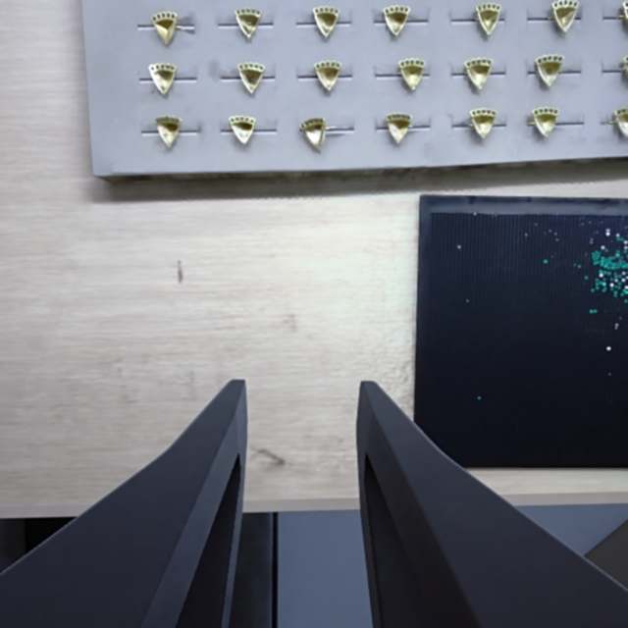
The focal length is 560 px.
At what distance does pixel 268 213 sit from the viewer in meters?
0.22

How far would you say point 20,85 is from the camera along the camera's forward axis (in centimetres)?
21.0

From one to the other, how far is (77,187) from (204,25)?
7.7cm

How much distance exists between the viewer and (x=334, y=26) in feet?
0.66

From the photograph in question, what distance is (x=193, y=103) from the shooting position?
0.658ft

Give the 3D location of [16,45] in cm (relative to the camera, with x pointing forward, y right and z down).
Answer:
(20.9, -11.2, -10.1)

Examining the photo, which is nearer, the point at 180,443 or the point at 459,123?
the point at 180,443

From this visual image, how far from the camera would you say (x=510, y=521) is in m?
0.06

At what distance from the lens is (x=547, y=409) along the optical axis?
0.22 metres

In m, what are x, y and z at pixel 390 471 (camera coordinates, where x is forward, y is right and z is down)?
(0.080, 0.011, 0.023)

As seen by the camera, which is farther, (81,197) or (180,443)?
(81,197)

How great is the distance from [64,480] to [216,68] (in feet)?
0.55

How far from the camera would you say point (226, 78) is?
20.0 cm

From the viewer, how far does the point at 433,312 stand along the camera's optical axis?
0.22 meters

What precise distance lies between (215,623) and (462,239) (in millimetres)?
168

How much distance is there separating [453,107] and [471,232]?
47mm

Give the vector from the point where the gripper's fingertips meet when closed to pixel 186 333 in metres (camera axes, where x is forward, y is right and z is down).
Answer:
(0.105, -0.048, -0.011)

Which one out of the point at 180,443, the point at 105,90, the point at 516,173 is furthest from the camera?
the point at 516,173

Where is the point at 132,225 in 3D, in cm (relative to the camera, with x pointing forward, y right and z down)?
(21.6, -7.0, -3.4)

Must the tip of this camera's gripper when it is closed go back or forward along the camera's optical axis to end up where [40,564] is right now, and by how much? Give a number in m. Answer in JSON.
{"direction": "back", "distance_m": 0.062}

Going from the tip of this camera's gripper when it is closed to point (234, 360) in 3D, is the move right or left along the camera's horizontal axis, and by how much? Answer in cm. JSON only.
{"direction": "left", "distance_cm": 2.9}

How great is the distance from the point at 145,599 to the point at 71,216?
0.19 meters

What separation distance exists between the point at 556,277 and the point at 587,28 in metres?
0.09

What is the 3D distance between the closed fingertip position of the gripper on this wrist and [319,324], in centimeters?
10.7

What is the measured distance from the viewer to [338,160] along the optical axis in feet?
0.67

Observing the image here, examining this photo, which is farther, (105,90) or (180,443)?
(105,90)

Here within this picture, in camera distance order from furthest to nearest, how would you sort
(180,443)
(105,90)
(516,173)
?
(516,173) → (105,90) → (180,443)
